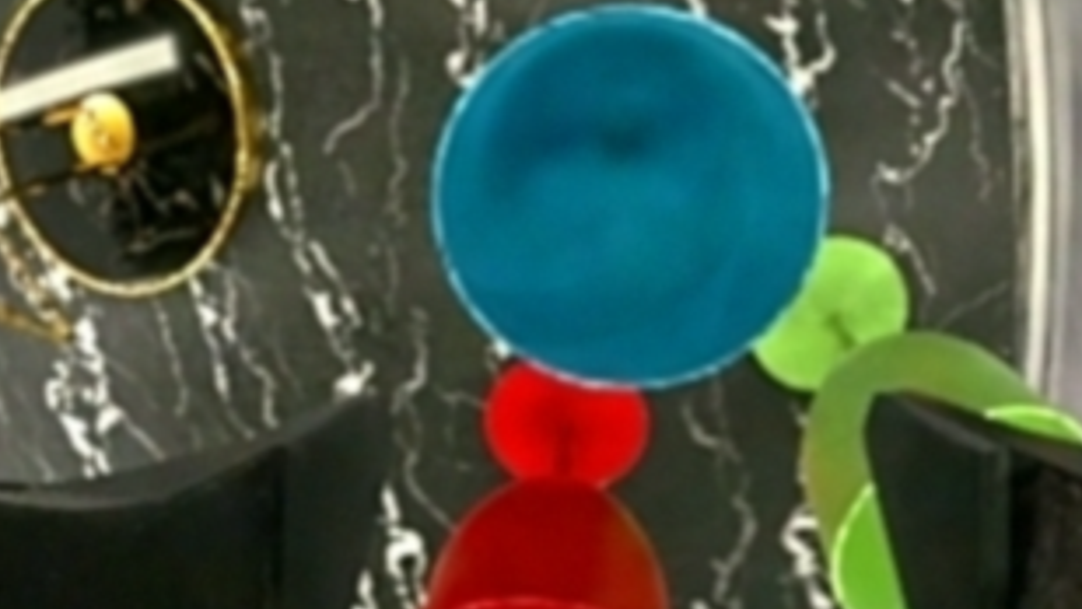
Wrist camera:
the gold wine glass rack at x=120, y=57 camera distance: 28.9 cm
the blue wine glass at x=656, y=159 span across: 8.5 cm
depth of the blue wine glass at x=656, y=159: 25.6 cm
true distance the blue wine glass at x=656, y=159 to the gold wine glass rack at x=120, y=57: 24.3 cm
